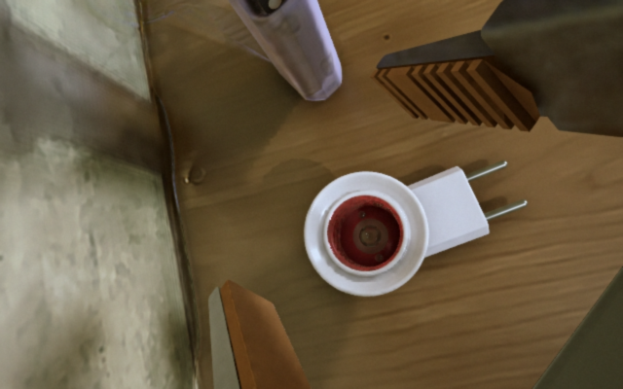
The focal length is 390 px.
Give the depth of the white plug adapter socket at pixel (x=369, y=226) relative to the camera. 0.166 meters
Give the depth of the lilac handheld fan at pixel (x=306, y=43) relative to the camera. 0.152 meters
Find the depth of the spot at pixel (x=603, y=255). 0.161 meters
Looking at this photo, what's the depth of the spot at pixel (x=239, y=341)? 0.072 meters
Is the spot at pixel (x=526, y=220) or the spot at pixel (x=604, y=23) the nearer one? The spot at pixel (x=604, y=23)
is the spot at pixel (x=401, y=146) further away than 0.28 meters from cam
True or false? False
